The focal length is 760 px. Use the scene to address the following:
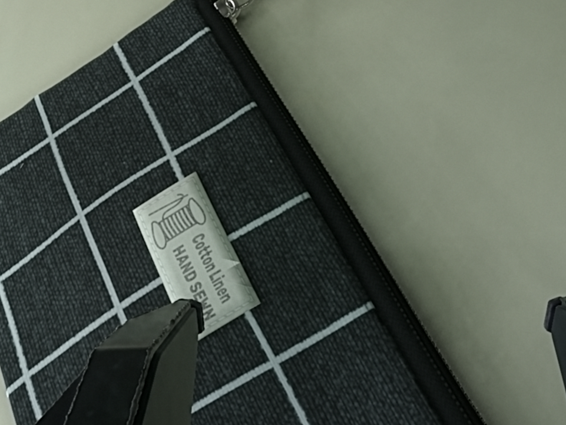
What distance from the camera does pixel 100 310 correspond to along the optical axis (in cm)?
23.3

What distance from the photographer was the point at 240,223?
228 millimetres

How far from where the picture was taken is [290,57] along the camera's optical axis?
270mm

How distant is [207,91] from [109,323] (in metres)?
0.084

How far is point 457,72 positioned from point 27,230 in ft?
0.501

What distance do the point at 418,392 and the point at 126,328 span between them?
0.399ft

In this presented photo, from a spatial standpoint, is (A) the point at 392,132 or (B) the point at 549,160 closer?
(B) the point at 549,160

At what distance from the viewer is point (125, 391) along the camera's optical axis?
73 mm

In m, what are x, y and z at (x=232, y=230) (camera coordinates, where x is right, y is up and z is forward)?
(-0.015, -0.005, 0.228)

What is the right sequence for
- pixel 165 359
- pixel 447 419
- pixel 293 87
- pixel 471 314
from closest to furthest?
pixel 165 359
pixel 447 419
pixel 471 314
pixel 293 87

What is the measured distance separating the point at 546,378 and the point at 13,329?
0.544 ft

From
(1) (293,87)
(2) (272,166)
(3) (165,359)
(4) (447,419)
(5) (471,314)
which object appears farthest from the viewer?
(1) (293,87)

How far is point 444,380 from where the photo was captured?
0.193 meters

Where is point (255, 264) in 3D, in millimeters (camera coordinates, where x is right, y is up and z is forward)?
(-8, -15, 221)

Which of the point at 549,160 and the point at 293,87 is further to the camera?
the point at 293,87

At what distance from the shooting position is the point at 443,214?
22.5 centimetres

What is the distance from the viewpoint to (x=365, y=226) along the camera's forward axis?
0.767 feet

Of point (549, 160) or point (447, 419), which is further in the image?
point (549, 160)

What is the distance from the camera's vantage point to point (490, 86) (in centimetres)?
23.5

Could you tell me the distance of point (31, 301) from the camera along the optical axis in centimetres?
24.9

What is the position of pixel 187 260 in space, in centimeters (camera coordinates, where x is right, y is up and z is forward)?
(-2.9, -1.4, 22.7)

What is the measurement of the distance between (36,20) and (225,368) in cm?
19.8

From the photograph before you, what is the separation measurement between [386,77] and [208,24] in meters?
0.069
